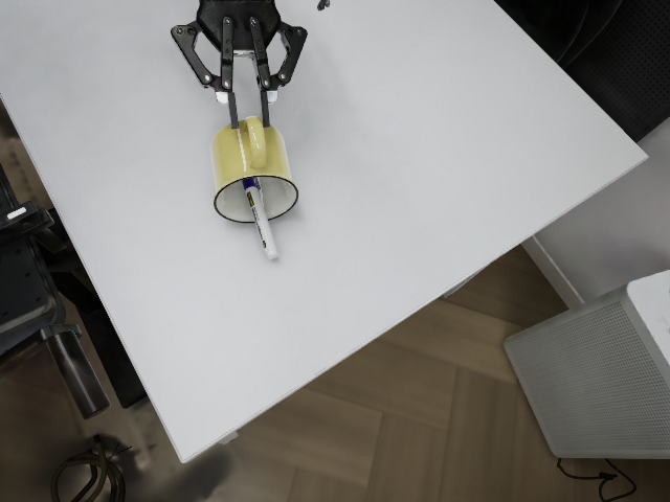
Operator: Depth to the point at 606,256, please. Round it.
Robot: Roughly 48 in from the viewpoint.
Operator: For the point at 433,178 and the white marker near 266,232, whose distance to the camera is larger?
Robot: The more distant is the point at 433,178.
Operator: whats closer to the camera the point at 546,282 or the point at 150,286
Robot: The point at 150,286 is nearer the lens.
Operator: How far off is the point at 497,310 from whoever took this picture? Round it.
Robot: Approximately 54 in.
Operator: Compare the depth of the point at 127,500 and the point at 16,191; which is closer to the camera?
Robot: The point at 127,500 sits closer.
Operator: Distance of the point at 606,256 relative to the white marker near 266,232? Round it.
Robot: Roughly 43 in.
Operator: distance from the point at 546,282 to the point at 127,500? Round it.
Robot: Around 52 in.
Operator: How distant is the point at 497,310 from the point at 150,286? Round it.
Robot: Estimated: 45 in.
